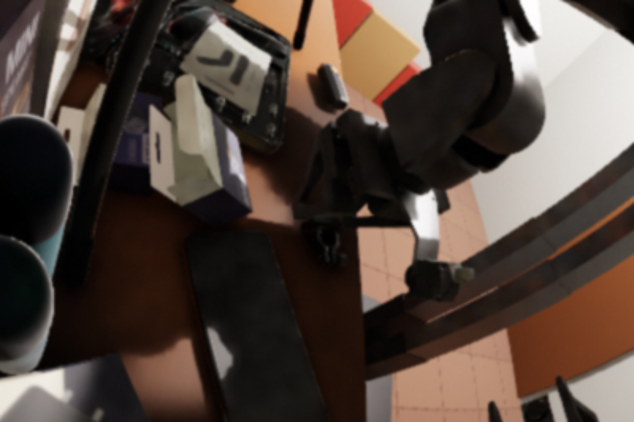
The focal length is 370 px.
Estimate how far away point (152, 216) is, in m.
0.261
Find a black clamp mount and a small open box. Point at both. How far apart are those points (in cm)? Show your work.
Black clamp mount: at (319, 224), depth ≈ 33.5 cm
Small open box: at (190, 151), depth ≈ 21.2 cm
Offset across the image ≈ 10.3 cm
Depth offset = 33.5 − 21.2 = 12.3 cm
Distance = √(offset across the image² + depth offset²) = √(10.3² + 12.3²) = 16.0 cm
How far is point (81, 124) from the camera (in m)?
0.266
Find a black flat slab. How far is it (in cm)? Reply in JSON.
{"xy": [222, 267], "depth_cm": 26.0}
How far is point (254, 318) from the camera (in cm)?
24.9
